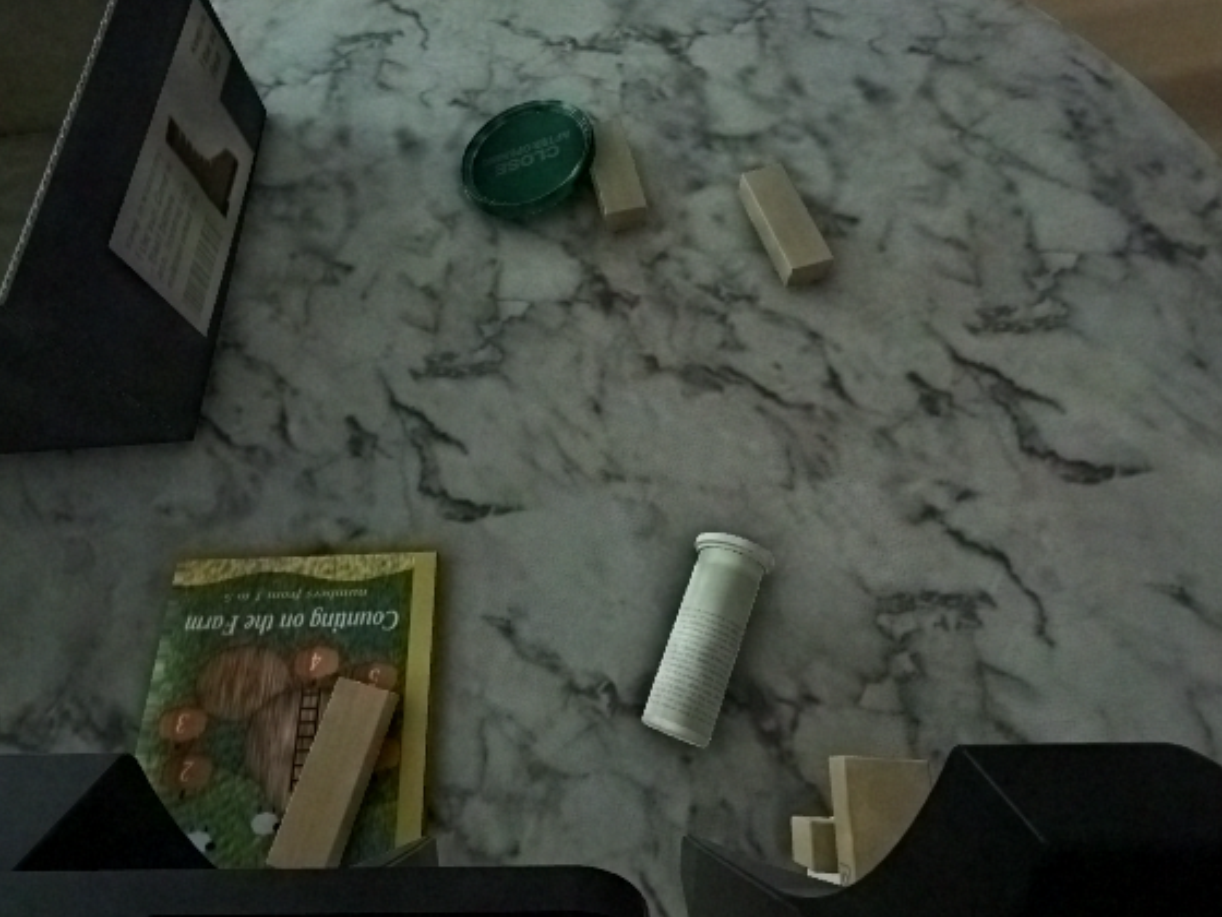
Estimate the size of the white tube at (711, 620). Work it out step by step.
Physical size ~ 7.9 cm
Edges: (673, 735), (734, 552)
Size in the image = sqrt((734 - 673)**2 + (735 - 552)**2) = 193 px
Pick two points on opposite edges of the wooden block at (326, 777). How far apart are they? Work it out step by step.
Physical size ~ 2.6 cm
Edges: (303, 769), (364, 791)
Size in the image = sqrt((364 - 303)**2 + (791 - 769)**2) = 65 px
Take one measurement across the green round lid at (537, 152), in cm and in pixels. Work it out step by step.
Physical size ~ 8.5 cm
Edges: (465, 189), (591, 126)
Size in the image = sqrt((591 - 465)**2 + (189 - 126)**2) = 141 px
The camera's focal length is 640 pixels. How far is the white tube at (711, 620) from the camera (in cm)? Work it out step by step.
Depth = focal length * physical size / size in the image = 640 * 7.9 / 193 = 26.2 cm
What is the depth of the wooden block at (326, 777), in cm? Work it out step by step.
Depth = focal length * physical size / size in the image = 640 * 2.6 / 65 = 25.6 cm
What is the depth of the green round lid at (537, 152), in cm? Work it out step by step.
Depth = focal length * physical size / size in the image = 640 * 8.5 / 141 = 38.6 cm
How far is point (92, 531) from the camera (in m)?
0.343
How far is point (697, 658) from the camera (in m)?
0.262
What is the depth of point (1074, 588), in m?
0.287
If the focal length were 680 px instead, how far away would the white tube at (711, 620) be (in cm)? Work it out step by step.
Depth = focal length * physical size / size in the image = 680 * 7.9 / 193 = 27.8 cm
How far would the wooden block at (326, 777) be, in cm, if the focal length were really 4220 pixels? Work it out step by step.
Depth = focal length * physical size / size in the image = 4220 * 2.6 / 65 = 168.8 cm
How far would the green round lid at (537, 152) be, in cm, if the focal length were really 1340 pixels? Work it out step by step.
Depth = focal length * physical size / size in the image = 1340 * 8.5 / 141 = 80.8 cm
